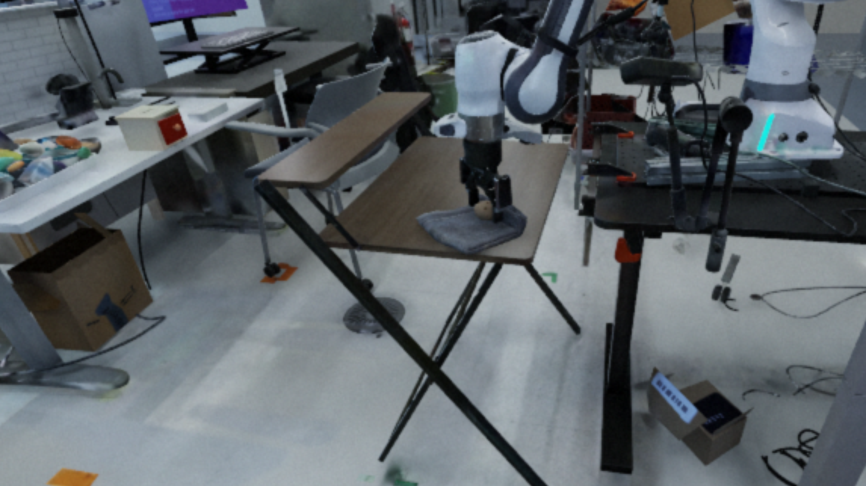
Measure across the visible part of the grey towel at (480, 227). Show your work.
Real span ≈ 19.4 cm
Edge pixels: (430, 236), (527, 219)
Apparent span = √((527 − 430)² + (236 − 219)²) = 98 px
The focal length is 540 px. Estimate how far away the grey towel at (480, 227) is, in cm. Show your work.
Distance = focal length × real span / apparent span = 540 × 19.4 / 98 = 106.9 cm
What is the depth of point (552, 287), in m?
2.16
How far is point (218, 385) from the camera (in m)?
1.74
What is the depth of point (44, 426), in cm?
160.9
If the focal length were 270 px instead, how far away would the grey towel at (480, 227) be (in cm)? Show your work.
Distance = focal length × real span / apparent span = 270 × 19.4 / 98 = 53.4 cm
